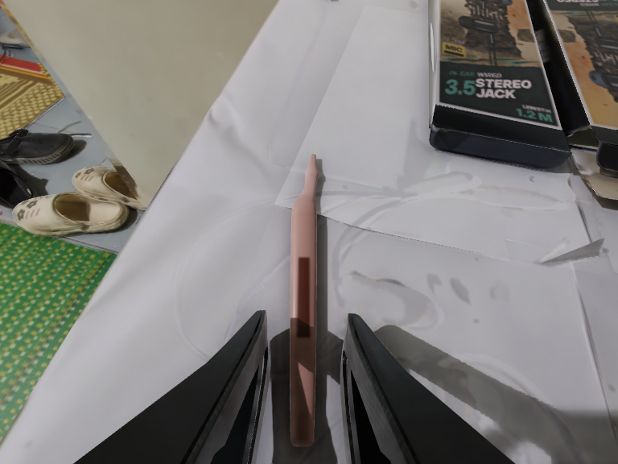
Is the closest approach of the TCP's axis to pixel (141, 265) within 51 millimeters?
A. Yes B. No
B
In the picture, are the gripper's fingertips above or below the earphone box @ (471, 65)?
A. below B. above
A
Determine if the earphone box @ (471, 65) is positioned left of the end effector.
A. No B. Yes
A
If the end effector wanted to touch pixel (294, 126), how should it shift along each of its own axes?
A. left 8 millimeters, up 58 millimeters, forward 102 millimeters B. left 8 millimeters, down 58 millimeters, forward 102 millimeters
A
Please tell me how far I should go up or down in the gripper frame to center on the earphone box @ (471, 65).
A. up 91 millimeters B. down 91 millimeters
A
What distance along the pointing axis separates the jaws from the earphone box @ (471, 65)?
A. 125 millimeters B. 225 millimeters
A
